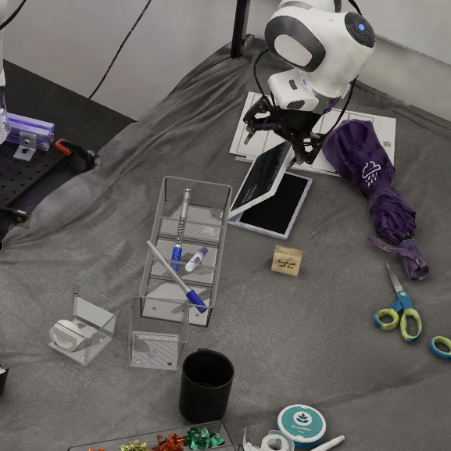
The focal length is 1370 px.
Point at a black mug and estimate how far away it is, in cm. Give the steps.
Position in the image: (208, 379)
Endpoints: (180, 384), (230, 389)
Size in pixels = √((230 - 180)² + (389 - 384)²) = 50 px
True size ≈ 7.9 cm
Depth = focal length × true size / size in pixels = 1370 × 7.9 / 50 = 216.5 cm
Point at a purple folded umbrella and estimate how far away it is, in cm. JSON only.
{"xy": [374, 170], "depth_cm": 263.0}
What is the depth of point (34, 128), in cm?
263.5
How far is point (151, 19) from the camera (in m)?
3.164
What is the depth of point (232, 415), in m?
2.227
